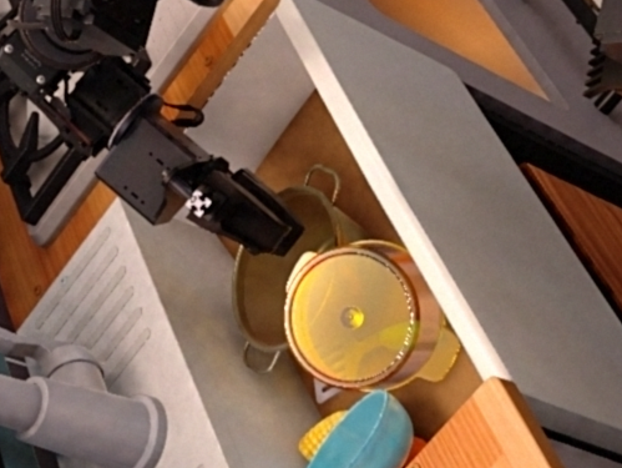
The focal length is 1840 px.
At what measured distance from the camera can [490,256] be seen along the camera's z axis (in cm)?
92.8

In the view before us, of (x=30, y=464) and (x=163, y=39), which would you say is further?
(x=163, y=39)

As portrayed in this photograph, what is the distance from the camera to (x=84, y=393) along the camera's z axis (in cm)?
97.1

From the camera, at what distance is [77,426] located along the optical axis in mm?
961

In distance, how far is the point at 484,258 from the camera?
36.19 inches

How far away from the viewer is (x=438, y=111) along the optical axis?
1.058 metres

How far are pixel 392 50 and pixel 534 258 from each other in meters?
0.188

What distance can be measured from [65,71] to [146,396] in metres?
0.184

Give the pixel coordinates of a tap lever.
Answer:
(60, 353)

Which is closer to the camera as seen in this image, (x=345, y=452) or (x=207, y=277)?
(x=345, y=452)

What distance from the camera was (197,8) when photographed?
42.24 inches

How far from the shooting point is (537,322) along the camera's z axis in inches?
35.30

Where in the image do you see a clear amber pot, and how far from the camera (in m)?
(395, 315), 0.937 m

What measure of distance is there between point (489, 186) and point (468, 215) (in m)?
0.062

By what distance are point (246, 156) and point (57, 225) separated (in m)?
0.125

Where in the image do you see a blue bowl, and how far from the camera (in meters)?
[343,461], 0.984 meters

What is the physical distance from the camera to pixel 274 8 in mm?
1053

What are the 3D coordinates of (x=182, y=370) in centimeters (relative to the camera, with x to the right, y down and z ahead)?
(-7.0, 7.4, 99.6)

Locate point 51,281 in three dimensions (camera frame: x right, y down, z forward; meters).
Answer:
(-0.159, 0.029, 1.130)
